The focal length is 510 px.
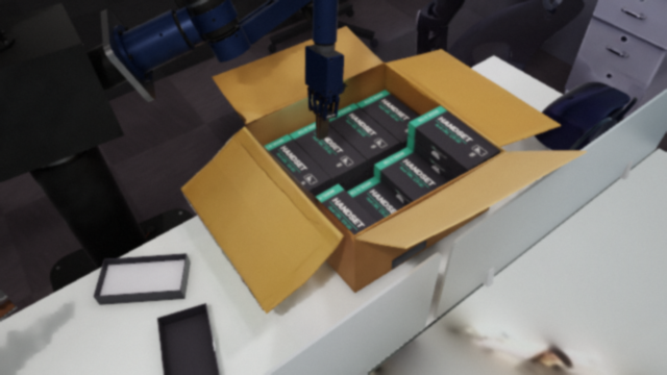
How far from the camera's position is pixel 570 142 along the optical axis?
1284 mm

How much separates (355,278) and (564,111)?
0.690m

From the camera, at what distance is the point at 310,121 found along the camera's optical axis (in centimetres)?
137.5

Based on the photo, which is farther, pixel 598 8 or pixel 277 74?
pixel 598 8

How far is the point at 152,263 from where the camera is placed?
122.5 centimetres

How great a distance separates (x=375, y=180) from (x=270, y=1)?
1.658 ft

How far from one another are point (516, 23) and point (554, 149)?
4.241ft

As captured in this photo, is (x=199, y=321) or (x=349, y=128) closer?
(x=199, y=321)

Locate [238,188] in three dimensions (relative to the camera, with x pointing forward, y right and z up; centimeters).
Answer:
(117.9, -22.0, -0.1)

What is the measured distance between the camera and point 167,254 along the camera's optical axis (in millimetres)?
1208

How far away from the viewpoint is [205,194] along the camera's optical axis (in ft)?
3.970

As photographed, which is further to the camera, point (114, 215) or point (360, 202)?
point (114, 215)

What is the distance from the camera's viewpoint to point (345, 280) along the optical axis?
1173mm

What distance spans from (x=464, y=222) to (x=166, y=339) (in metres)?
0.744

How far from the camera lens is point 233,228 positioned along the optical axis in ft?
3.714

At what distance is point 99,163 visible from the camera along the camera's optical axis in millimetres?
1230

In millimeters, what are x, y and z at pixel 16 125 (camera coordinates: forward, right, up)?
(1017, -630, 123)
